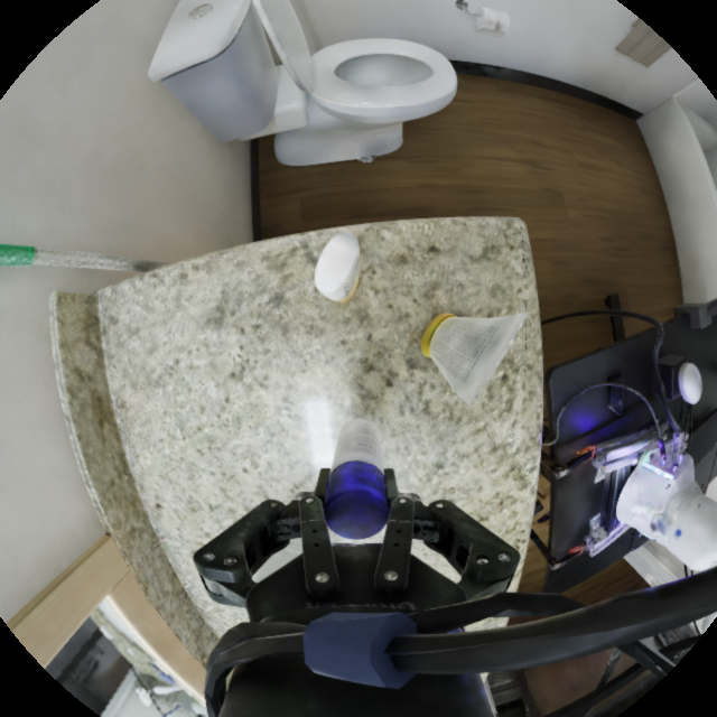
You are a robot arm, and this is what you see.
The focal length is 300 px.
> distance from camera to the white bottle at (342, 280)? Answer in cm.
Somewhere near 18.0 centimeters.
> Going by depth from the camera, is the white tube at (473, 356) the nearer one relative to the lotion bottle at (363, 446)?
yes
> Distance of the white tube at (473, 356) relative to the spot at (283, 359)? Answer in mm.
approx 196 millimeters
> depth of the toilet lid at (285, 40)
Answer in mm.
Approximately 398 millimeters.
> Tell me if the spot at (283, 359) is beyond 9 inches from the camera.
yes
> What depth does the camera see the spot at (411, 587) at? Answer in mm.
The depth is 89 millimeters.
